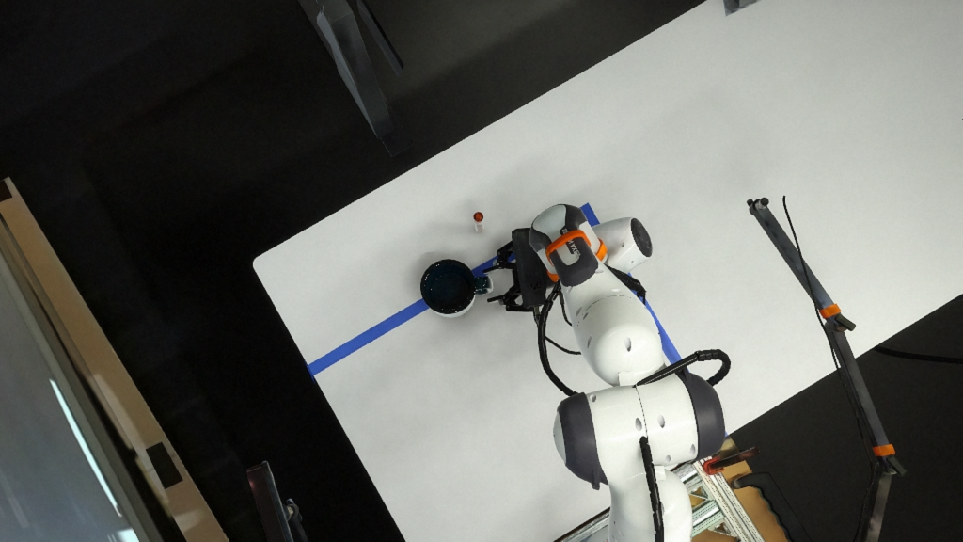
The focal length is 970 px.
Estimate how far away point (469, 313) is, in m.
1.881
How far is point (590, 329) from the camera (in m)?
1.281
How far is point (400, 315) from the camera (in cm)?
188.4
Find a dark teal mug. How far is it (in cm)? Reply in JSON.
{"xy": [457, 291], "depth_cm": 187.5}
